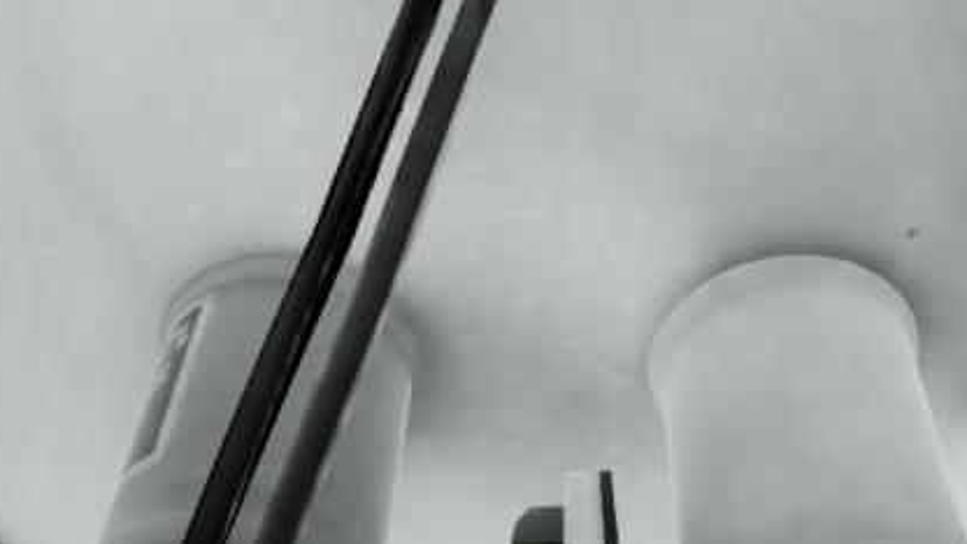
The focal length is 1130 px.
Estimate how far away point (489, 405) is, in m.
0.19
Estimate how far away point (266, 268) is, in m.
0.17
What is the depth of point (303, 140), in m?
0.16
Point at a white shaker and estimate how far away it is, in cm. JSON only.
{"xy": [810, 487], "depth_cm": 13.7}
